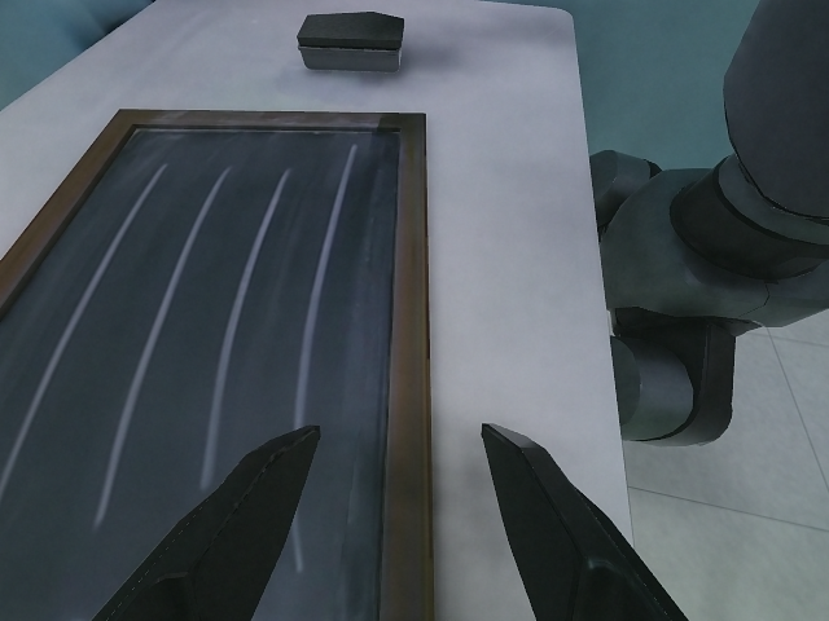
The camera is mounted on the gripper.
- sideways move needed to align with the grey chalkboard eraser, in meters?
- Left: 0.067 m
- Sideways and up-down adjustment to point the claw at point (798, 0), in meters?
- Right: 0.174 m and up: 0.177 m
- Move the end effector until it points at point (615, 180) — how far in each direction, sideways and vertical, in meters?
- Right: 0.221 m and up: 0.150 m
